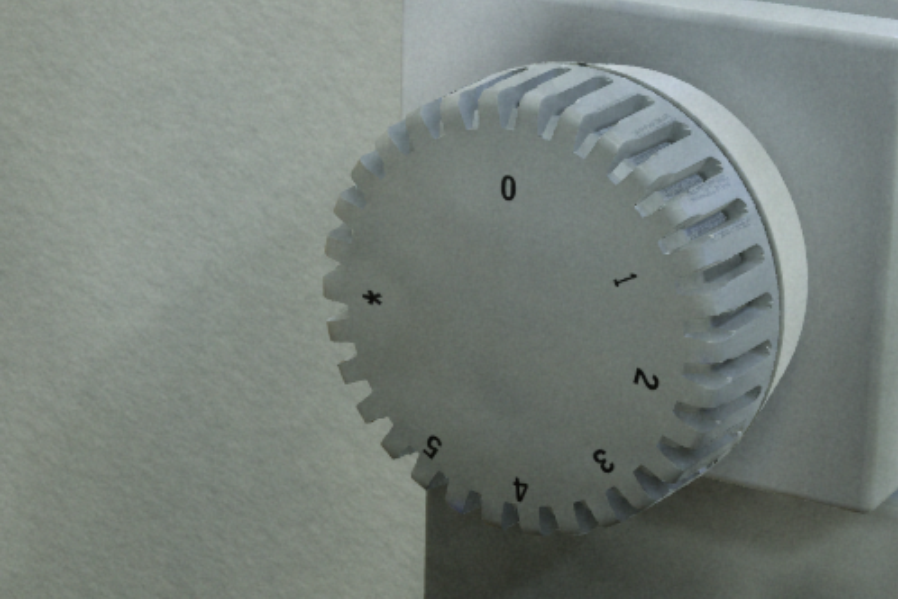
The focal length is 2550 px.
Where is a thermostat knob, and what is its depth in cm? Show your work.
Location: (617, 347)
Opposite edges: (449, 93), (654, 505)
Size in the image = √((654 − 449)² + (505 − 93)²) = 460 px
True size ≈ 5.8 cm
Distance from the camera = focal length × true size ÷ size in the image = 2550 × 5.8 ÷ 460 = 32.2 cm
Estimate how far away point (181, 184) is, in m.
0.564
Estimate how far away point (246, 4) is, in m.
0.545
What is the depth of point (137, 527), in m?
0.592
